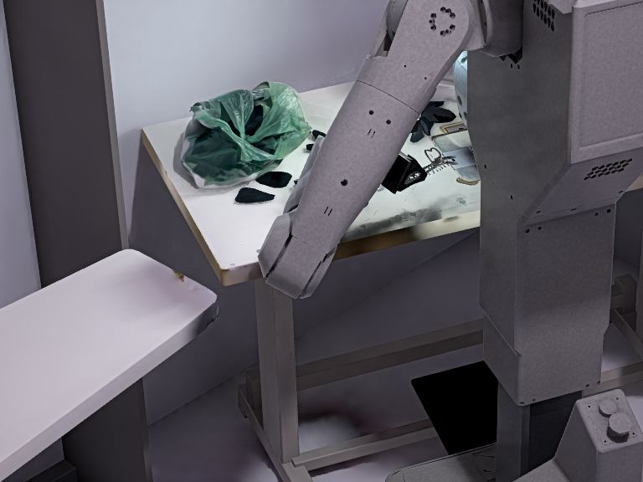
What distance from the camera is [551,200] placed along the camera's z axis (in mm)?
3290

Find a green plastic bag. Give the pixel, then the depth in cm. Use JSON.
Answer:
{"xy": [280, 124], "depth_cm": 389.0}

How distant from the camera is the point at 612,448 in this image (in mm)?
3411

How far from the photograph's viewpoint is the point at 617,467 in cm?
343.7

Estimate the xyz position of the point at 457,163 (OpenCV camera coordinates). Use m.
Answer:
(0.252, -0.144, 3.803)

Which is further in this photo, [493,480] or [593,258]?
[493,480]

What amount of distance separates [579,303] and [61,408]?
0.902m

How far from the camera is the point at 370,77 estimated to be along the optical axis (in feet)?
10.341

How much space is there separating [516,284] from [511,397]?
26.7 cm

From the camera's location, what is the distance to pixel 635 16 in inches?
119.20

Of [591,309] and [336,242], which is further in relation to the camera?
[591,309]

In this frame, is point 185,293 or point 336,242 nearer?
point 336,242

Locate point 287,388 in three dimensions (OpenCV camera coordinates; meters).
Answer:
(-0.068, 0.298, 4.142)

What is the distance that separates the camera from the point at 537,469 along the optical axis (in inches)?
142.40

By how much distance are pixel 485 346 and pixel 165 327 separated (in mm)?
590

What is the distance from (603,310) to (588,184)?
36.1 cm

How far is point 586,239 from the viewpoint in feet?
11.331

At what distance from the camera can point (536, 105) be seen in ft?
10.482
